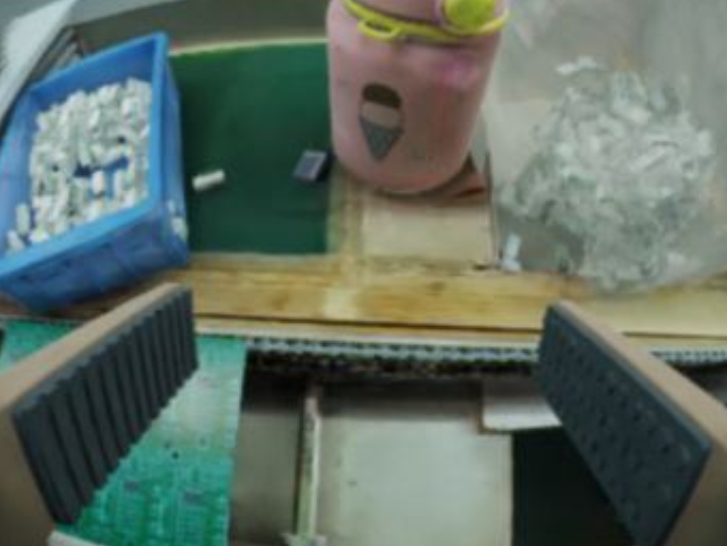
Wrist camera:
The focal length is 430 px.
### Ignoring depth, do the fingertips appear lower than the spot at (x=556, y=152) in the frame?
Yes.

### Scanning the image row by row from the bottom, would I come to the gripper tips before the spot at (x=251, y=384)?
No.

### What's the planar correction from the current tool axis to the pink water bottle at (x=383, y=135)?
Right: 0.6 cm, up: 5.4 cm.

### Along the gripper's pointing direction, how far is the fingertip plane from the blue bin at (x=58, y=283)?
9.8 cm.

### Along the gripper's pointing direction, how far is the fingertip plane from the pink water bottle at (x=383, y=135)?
13.0 cm.

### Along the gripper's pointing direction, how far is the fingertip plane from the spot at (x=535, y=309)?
12.2 cm.

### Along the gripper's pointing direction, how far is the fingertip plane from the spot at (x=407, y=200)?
16.8 cm.

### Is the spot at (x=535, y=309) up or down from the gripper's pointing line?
Down.

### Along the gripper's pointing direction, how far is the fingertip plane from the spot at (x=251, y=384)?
19.4 cm.

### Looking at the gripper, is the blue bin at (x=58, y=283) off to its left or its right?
Left.

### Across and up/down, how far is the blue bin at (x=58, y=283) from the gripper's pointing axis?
Left: 17.9 cm, down: 1.6 cm.

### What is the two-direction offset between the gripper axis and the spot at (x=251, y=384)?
Left: 9.3 cm, down: 12.3 cm.

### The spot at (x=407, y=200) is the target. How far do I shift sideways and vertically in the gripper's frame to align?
Right: 2.2 cm, up: 1.8 cm.

